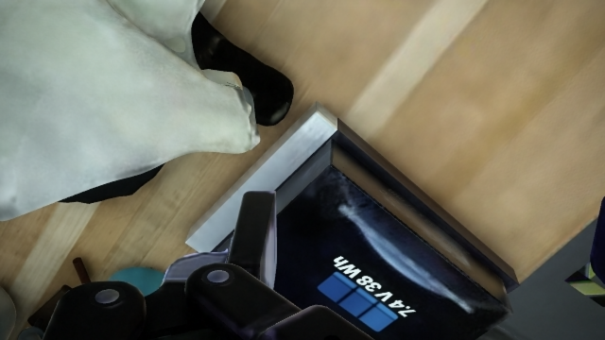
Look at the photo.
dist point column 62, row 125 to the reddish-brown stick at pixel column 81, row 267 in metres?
0.276 metres

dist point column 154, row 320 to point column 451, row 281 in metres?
0.339 metres

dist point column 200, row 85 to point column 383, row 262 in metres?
0.193 metres

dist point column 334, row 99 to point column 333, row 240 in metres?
0.096 metres

